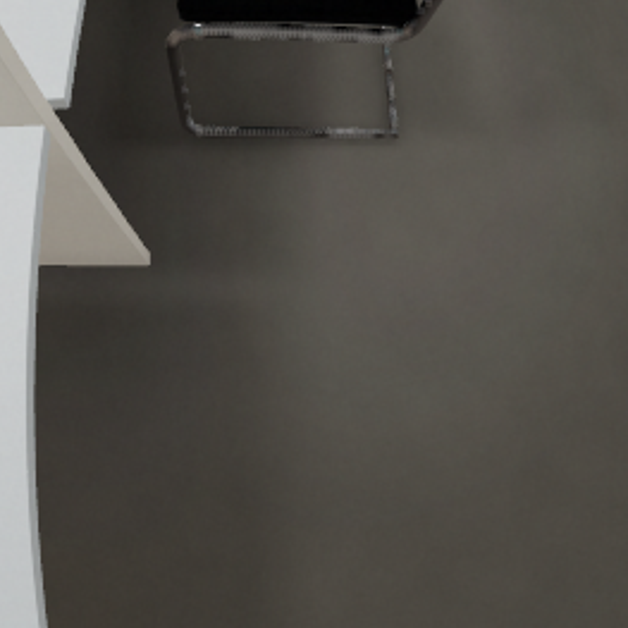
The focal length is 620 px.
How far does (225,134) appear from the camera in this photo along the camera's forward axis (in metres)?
1.372

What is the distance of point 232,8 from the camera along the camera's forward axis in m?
0.925

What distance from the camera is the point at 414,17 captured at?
93.4cm

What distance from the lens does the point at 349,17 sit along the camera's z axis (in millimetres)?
958

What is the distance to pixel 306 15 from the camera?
3.110ft

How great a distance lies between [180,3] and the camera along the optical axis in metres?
0.916

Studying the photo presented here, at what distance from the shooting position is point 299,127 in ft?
4.556

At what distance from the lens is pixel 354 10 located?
0.944 meters
